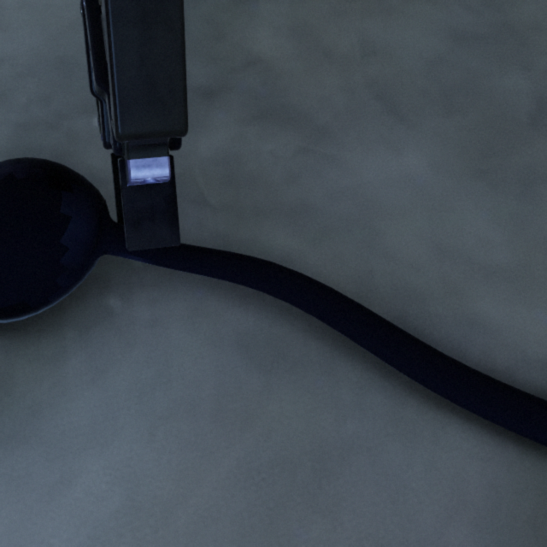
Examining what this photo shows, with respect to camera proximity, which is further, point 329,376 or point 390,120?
point 390,120

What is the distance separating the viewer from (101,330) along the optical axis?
1.302 feet

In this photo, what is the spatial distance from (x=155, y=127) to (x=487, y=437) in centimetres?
20.9

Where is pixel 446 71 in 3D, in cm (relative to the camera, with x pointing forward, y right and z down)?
(52.5, 10.8, -12.7)

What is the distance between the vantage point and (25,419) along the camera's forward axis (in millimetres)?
368

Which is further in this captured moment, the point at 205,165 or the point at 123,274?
the point at 205,165

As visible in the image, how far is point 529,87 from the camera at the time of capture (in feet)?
1.724

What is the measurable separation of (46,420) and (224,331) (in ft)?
0.301

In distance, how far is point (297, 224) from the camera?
0.445 meters

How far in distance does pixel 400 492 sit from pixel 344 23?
0.309 metres

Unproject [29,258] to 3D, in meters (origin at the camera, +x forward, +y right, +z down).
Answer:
(0.360, -0.105, -0.006)

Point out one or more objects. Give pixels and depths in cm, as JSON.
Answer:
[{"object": "dark ladle", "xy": [46, 213], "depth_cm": 36.4}]

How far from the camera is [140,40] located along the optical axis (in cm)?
29.2

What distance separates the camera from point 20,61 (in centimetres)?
48.8

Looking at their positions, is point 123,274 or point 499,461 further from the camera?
point 123,274

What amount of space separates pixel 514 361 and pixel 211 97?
227 millimetres

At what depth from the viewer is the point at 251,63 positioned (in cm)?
50.9

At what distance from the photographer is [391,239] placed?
1.465 ft
